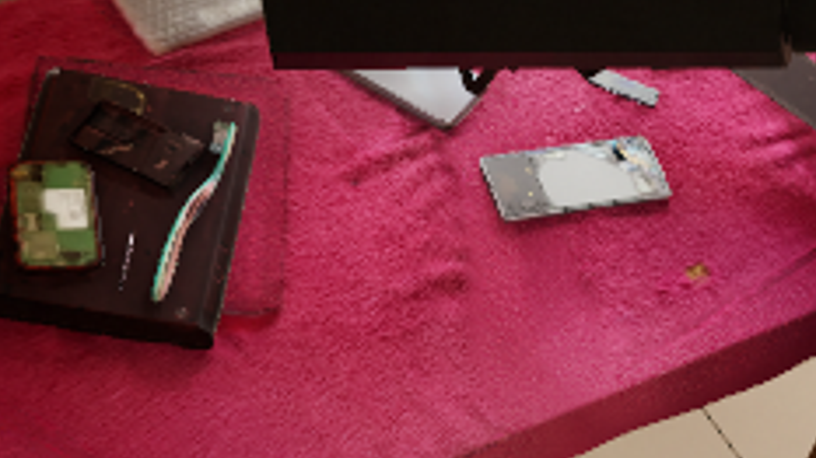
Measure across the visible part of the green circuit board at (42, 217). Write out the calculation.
True size: about 6.6 cm
Endpoints: (11, 221), (97, 212)
Size in the image = sqrt((97 - 11)^2 + (221 - 212)^2) = 86 px
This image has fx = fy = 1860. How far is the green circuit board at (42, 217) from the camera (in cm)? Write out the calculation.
Depth = focal length * true size / size in the image = 1860 * 6.6 / 86 = 142.7 cm
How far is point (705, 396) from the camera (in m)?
1.562
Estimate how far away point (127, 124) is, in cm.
152.1
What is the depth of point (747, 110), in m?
1.696
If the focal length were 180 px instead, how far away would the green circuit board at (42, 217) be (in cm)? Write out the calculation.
Depth = focal length * true size / size in the image = 180 * 6.6 / 86 = 13.8 cm
